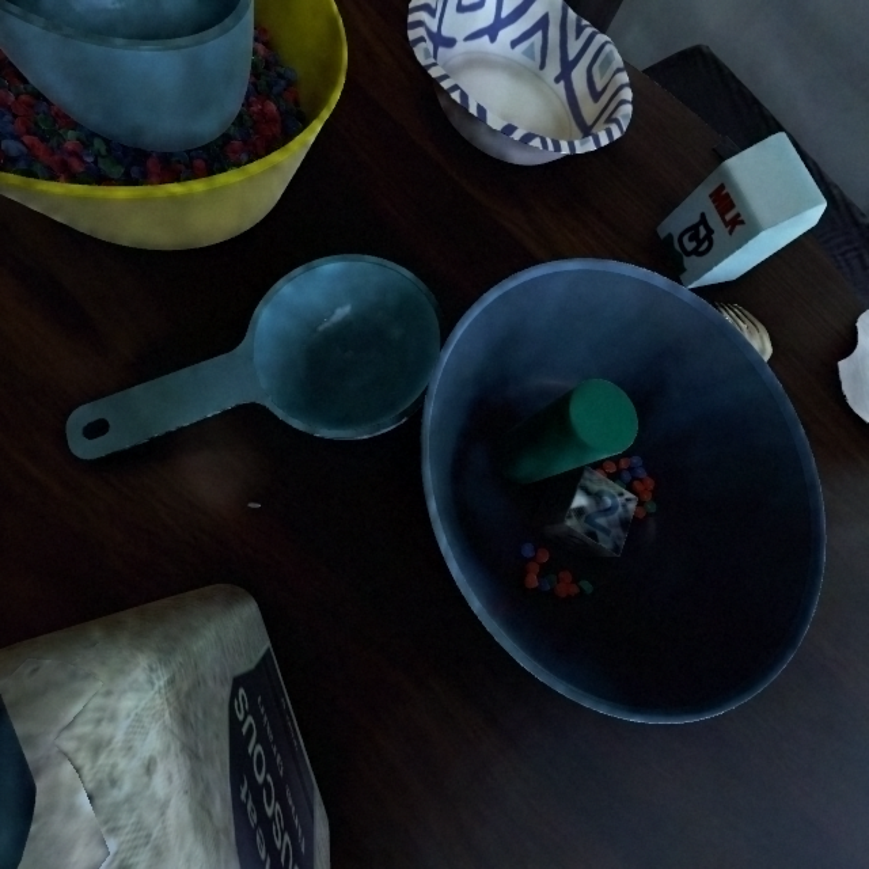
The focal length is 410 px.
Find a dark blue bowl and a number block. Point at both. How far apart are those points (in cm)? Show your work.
Dark blue bowl: at (729, 458), depth ≈ 19.8 cm
Number block: at (585, 503), depth ≈ 17.9 cm
Difference across the image ≈ 7.9 cm
Depth difference = 19.8 - 17.9 = 1.9 cm
Distance = sqrt(difference across the image^2 + depth difference^2) = sqrt(7.9^2 + 1.9^2) = 8.1 cm
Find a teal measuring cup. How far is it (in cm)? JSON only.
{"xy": [350, 325], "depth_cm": 19.7}
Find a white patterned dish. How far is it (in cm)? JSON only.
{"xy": [519, 69], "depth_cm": 29.8}
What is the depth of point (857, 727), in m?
0.224
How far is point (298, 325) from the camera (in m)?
0.186
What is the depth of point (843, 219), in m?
0.934
